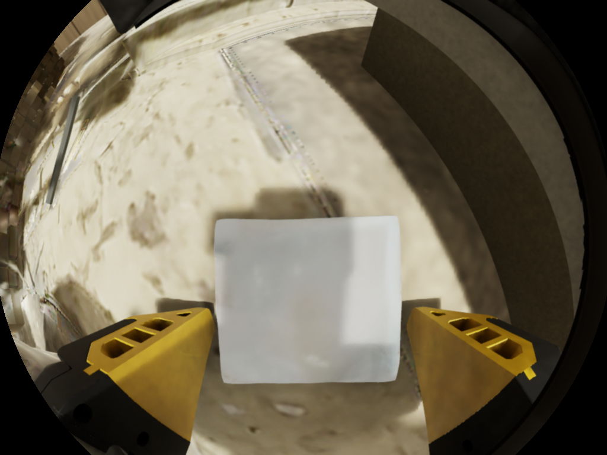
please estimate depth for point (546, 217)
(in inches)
2
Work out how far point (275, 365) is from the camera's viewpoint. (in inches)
3
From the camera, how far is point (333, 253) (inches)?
4
